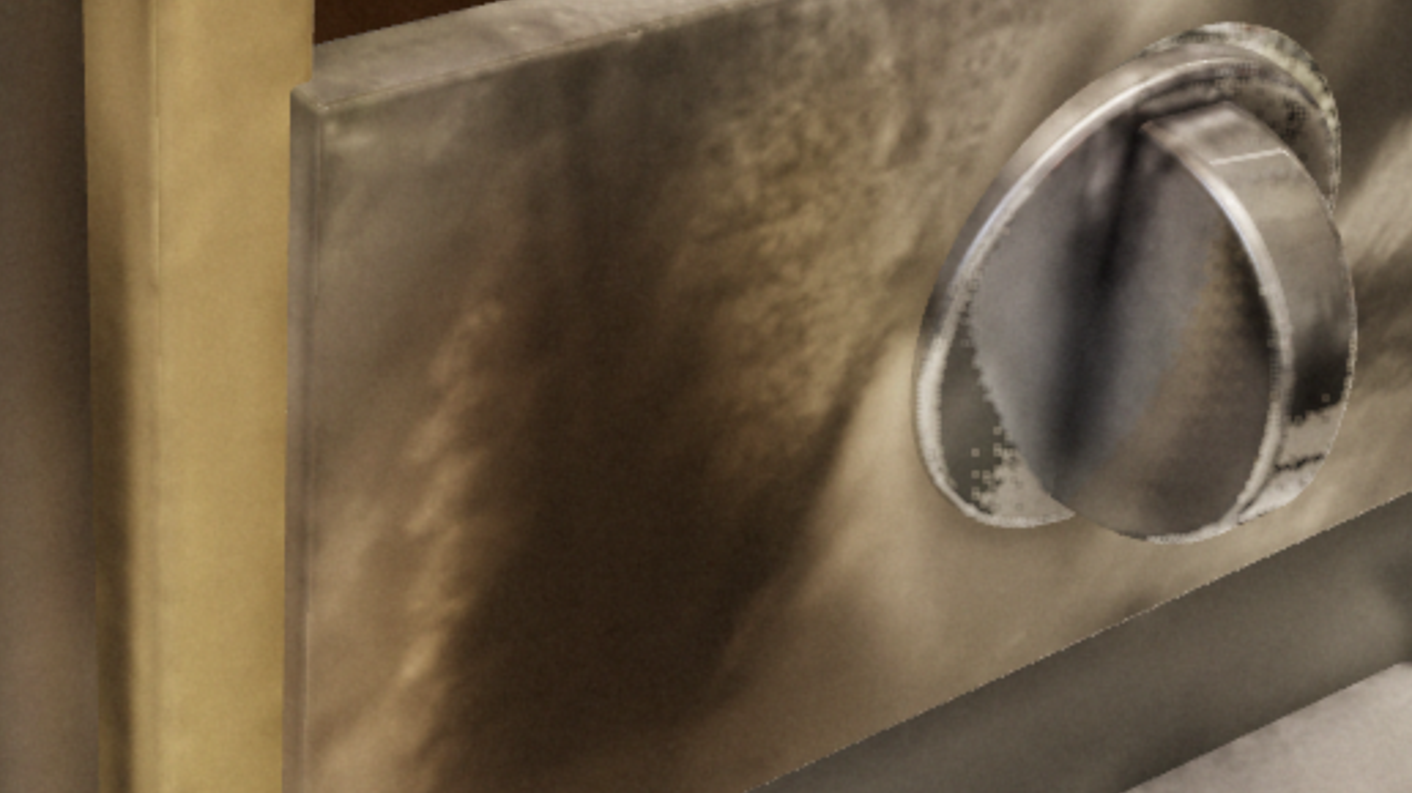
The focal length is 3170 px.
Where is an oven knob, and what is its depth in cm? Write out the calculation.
Pixel: (1071, 362)
Edge pixels: (941, 267), (1354, 310)
Apparent size = √((1354 - 941)² + (310 - 267)²) = 415 px
Real size ≈ 3.6 cm
Distance = focal length · real size / apparent size = 3170 · 3.6 / 415 = 27.5 cm
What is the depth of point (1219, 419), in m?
0.280
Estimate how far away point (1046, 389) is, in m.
0.288
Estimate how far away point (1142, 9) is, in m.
0.276
